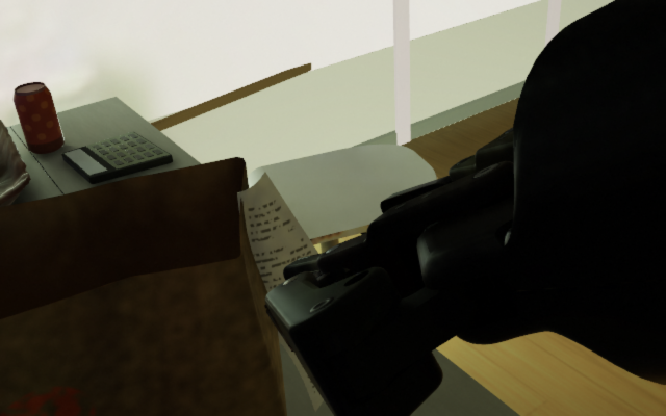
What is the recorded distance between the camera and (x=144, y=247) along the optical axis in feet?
1.33

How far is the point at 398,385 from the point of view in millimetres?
137

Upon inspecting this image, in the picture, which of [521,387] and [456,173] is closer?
[456,173]

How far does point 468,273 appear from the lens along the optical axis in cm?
13.4

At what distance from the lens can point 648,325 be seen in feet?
0.36

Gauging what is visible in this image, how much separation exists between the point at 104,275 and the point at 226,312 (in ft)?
0.27

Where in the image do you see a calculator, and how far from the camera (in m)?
[106, 157], 1.272 m

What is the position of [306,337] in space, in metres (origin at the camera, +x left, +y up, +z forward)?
(0.005, -0.024, 0.134)

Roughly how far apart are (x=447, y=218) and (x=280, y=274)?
264mm

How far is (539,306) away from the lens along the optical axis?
4.98 inches

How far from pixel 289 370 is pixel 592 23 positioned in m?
0.71

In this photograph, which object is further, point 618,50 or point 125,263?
point 125,263

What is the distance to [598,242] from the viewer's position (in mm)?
109

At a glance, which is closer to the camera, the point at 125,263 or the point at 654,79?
the point at 654,79

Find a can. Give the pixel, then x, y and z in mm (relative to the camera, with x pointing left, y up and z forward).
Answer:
(33, 117), at (540, 164, 1291)

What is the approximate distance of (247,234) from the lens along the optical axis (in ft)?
1.30

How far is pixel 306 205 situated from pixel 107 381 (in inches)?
46.60

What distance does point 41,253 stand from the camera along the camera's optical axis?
0.38 metres

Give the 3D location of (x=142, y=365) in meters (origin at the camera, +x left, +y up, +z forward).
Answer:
(0.099, -0.081, 0.370)
